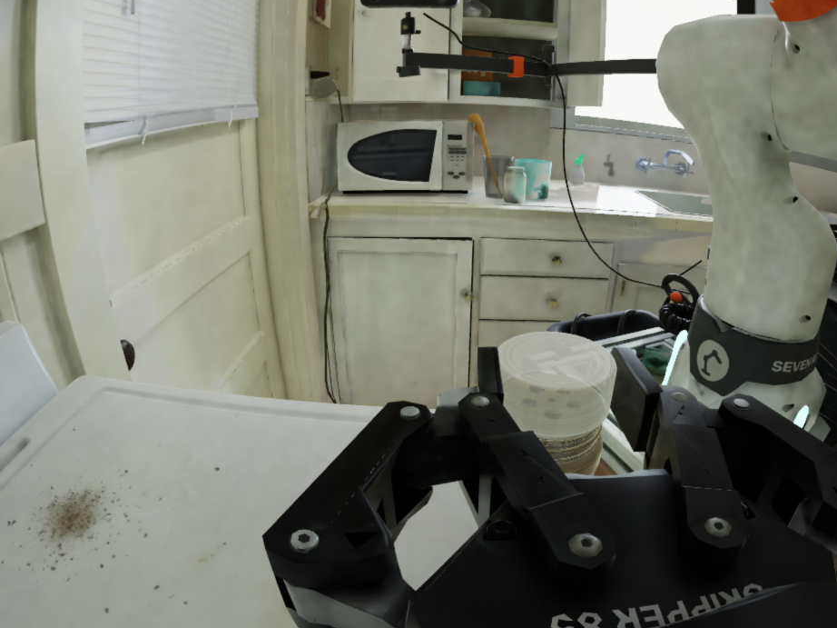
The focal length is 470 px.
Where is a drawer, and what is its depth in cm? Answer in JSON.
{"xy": [557, 264], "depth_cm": 148.7}
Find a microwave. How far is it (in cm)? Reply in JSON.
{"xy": [404, 150], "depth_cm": 151.5}
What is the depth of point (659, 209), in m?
1.565
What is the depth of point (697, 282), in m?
1.545
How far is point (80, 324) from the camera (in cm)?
45.4
